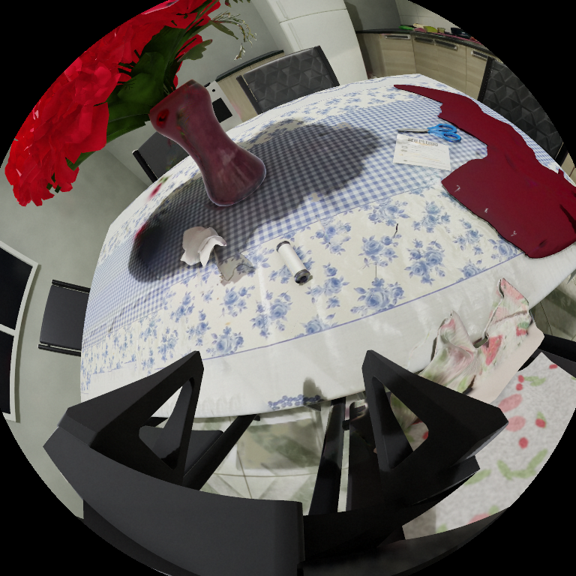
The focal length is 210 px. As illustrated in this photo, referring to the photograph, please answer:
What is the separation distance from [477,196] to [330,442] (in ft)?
1.257

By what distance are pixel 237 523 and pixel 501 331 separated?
0.885ft

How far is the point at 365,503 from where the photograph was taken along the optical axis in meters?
0.106

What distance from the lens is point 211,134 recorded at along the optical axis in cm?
27.6

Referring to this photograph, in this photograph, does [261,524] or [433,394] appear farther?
[433,394]

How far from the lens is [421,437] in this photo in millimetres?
143

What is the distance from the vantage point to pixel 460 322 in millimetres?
158

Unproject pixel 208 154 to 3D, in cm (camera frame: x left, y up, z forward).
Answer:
(13.6, 22.7, 30.1)

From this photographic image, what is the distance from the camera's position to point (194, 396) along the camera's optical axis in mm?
92

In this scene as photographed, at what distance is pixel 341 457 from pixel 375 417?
0.595 ft

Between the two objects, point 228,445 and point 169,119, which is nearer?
point 169,119

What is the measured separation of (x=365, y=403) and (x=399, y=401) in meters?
0.136

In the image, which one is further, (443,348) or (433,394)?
(443,348)

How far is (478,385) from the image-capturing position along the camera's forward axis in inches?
5.69

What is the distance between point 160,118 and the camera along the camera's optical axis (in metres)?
0.208

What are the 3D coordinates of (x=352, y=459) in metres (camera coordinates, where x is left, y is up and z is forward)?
(-0.069, -0.186, 0.174)

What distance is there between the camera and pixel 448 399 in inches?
1.92
